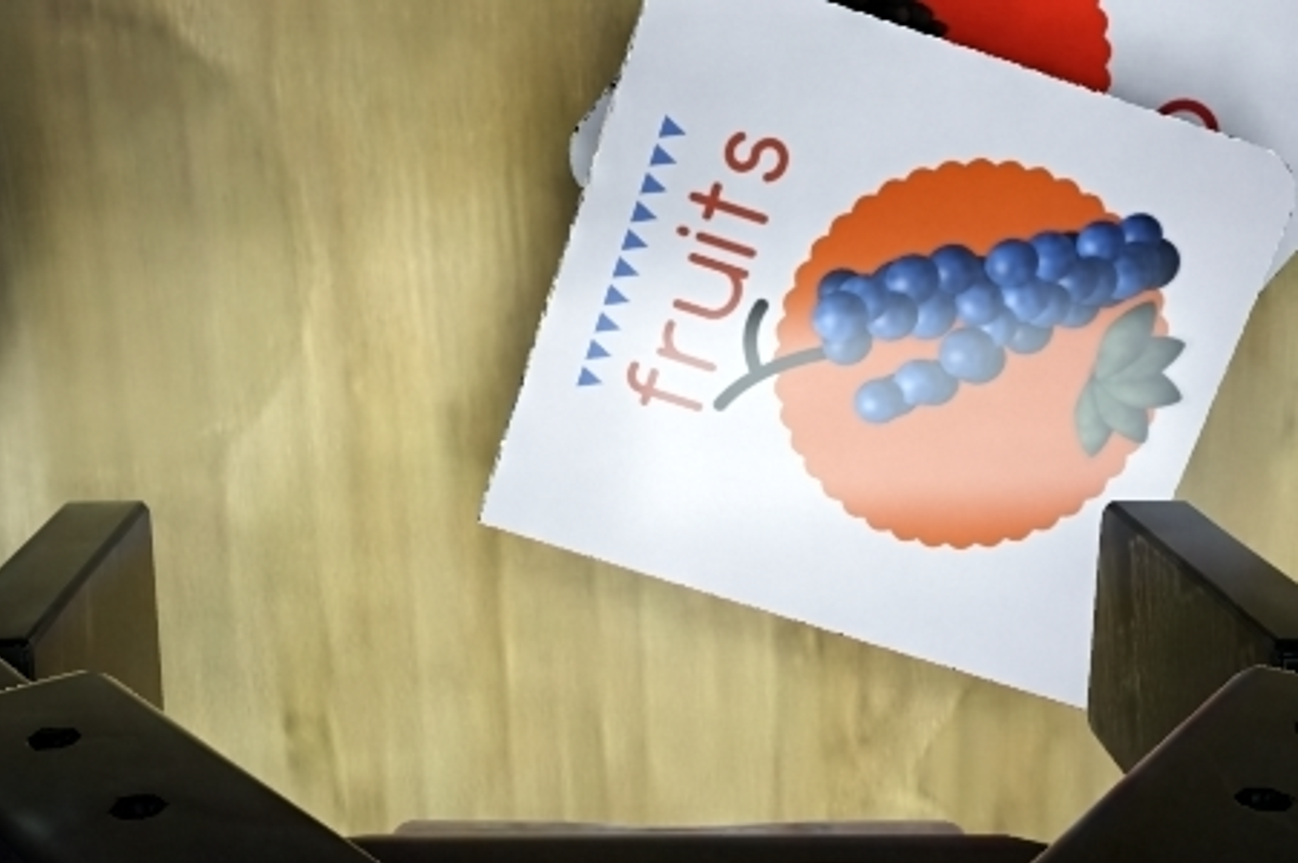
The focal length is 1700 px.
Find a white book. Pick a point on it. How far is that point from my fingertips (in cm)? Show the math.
Where the fingertips would meet: pixel (621, 566), depth ≈ 16.0 cm
White book: pixel (928, 461), depth ≈ 25.8 cm
Forward = object depth − fingertip depth = 25.8 − 16.0 = 9.8 cm
Right of the fingertips ≈ 5.0 cm
Down from the fingertips ≈ -1.0 cm
Straight-line distance = √(forward² + right² + down²) = √(9.8² + 5.0² + (-1.0)²) = 11.0 cm
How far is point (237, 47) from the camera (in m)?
0.271
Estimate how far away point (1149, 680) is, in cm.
13.5
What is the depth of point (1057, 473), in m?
0.258
